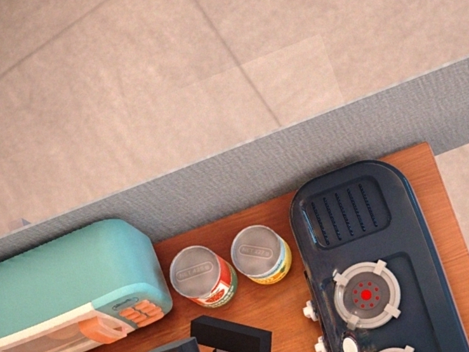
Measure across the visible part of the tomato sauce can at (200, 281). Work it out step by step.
Actual size ≈ 6.4 cm
Edge pixels: (191, 299), (216, 254)
Size in the image = sqrt((216 - 191)^2 + (299 - 254)^2) = 51 px
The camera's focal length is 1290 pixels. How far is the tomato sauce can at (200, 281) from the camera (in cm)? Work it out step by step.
Depth = focal length * actual size / size in the image = 1290 * 6.4 / 51 = 161.9 cm
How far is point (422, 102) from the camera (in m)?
1.545
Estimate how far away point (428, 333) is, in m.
1.550
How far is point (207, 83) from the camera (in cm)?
254.2
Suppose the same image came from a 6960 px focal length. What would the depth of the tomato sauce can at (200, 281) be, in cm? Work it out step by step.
Depth = focal length * actual size / size in the image = 6960 * 6.4 / 51 = 873.4 cm
